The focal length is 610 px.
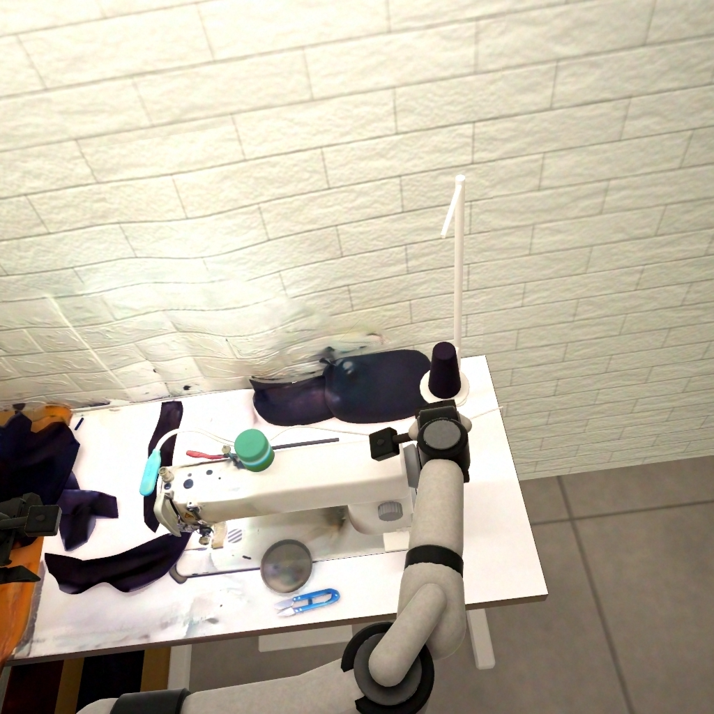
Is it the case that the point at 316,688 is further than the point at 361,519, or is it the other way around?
the point at 361,519

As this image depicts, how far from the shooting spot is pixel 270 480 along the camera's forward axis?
101.3 centimetres

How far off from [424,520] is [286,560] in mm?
548

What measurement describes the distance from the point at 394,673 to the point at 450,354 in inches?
22.08

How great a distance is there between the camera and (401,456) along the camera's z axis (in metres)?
1.01

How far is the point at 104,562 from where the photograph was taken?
46.16 inches

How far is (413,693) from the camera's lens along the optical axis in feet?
1.82

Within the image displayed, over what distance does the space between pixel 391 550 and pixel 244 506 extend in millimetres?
268

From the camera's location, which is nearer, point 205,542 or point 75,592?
point 205,542

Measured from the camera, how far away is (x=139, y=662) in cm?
166.4

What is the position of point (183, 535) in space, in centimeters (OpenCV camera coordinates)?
(-34.1, 34.9, 119.7)

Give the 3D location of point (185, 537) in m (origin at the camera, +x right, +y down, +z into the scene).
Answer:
(-0.335, 0.354, 1.193)

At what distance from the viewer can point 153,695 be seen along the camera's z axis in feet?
1.83

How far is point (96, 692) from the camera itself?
1596 millimetres

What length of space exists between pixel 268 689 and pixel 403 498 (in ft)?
1.71

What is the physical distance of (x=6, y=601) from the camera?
1.17 m

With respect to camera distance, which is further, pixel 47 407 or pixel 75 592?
pixel 47 407
